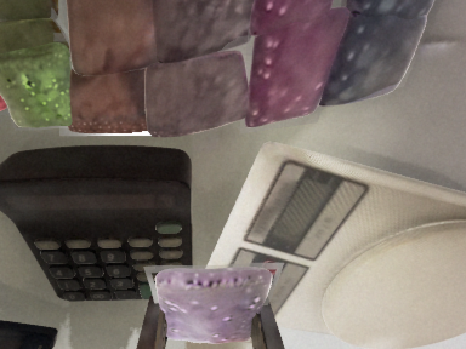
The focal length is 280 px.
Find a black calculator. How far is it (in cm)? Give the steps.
Position in the image: (113, 227)
Edge pixels: (14, 225), (192, 220)
Span in the image = sqrt((192 - 14)^2 + (225 - 220)^2) = 178 px
True span: about 11.7 cm
Depth = focal length * true span / span in the image = 280 * 11.7 / 178 = 18.4 cm
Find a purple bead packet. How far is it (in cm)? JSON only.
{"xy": [191, 292], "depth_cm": 9.5}
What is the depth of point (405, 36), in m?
0.130
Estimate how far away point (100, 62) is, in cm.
13.3
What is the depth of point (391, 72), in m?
0.139
